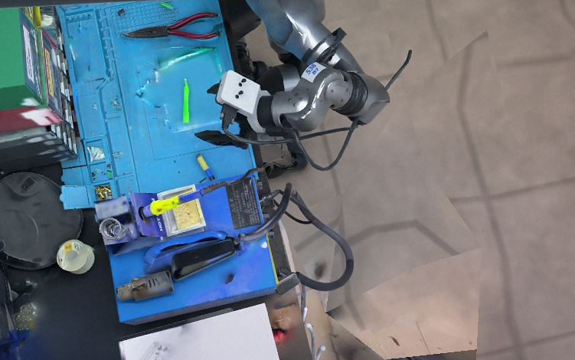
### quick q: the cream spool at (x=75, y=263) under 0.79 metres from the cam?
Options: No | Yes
No

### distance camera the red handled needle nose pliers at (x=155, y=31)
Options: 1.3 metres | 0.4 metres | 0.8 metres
1.3 metres

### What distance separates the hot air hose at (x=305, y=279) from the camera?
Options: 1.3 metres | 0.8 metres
1.3 metres

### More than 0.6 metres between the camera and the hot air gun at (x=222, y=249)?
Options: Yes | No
Yes

